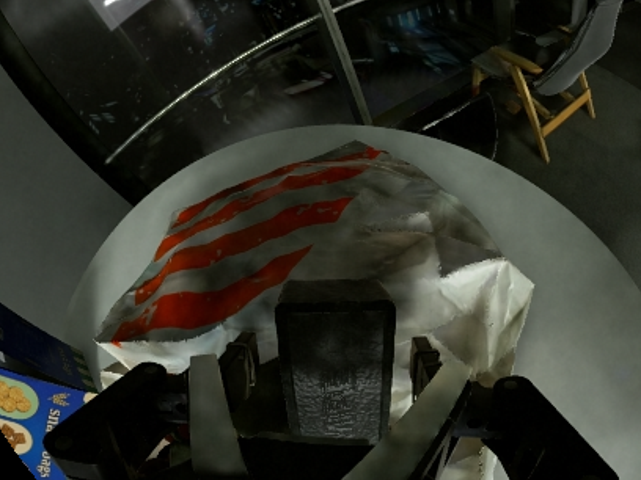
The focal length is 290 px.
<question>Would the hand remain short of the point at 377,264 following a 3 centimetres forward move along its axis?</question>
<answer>no</answer>
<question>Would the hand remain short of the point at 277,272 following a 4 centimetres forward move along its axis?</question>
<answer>no</answer>
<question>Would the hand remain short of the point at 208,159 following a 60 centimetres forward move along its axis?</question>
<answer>no</answer>
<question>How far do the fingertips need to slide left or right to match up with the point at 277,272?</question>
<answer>It's 0.034 metres to the left.</answer>
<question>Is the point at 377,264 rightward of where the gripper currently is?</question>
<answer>yes</answer>
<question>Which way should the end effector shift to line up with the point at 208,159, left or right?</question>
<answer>My answer: left.</answer>
